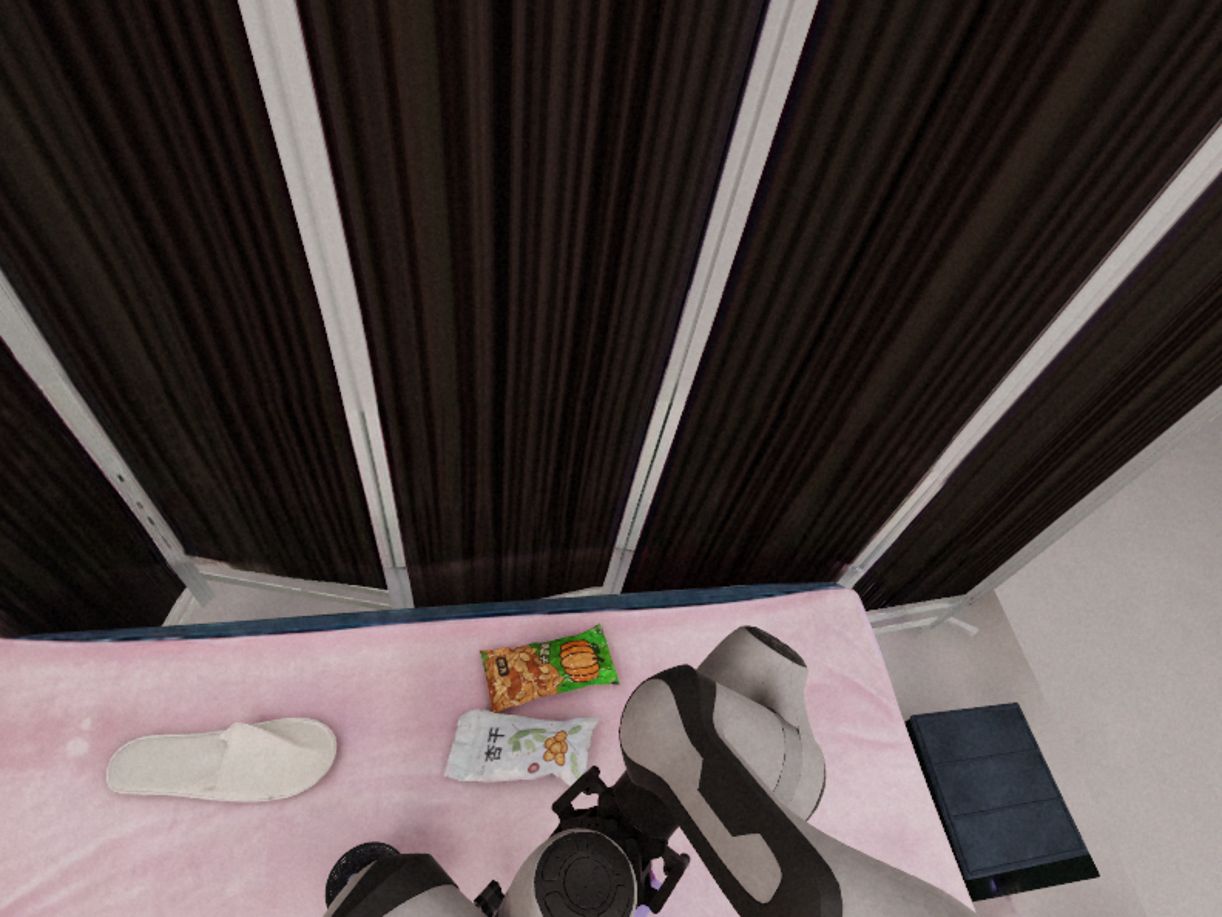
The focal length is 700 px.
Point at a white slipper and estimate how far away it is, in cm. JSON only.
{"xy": [232, 771], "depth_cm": 91.9}
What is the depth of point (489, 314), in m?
0.993
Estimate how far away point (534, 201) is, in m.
0.868
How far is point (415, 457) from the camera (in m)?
1.205
